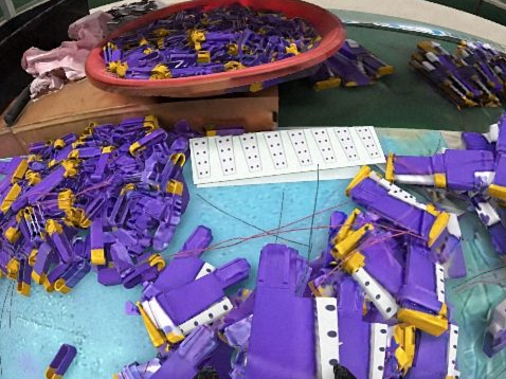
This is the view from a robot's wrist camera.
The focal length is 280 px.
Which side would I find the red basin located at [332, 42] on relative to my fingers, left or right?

Right

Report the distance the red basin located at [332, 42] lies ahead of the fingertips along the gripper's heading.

8.3 inches

